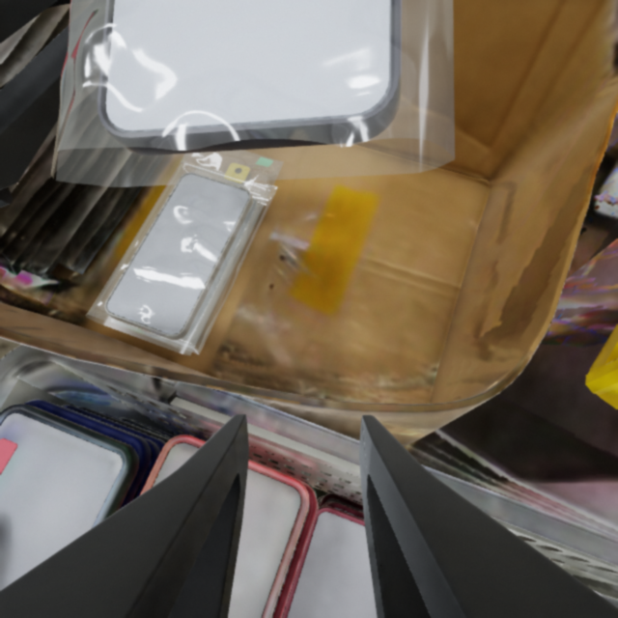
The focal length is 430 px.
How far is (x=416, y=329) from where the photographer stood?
0.376 m

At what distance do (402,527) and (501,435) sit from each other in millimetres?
394

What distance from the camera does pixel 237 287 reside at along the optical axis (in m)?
0.390

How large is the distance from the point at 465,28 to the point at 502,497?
32.7 centimetres

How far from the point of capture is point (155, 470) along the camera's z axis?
0.680 ft

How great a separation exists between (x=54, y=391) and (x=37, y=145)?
18.0cm

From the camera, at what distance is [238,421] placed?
0.339 feet

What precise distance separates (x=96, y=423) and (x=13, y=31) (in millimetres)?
181

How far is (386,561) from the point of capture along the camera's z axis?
0.090 metres

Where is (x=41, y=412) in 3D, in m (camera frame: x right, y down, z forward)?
(-0.136, 0.053, 0.217)

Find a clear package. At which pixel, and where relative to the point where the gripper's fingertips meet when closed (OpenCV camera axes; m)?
[182, 225], offset (-0.113, -0.109, 0.271)

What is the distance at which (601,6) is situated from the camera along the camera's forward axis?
0.896 feet

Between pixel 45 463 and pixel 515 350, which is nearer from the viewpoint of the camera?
pixel 45 463

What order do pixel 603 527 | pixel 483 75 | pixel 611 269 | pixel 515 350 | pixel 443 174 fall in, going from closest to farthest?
pixel 515 350 < pixel 603 527 < pixel 483 75 < pixel 611 269 < pixel 443 174

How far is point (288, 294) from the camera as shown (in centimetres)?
38.8

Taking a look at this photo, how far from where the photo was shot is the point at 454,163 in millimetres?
432

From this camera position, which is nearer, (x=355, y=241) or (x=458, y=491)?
(x=458, y=491)

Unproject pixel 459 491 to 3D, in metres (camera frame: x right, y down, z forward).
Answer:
(0.073, 0.089, 0.208)
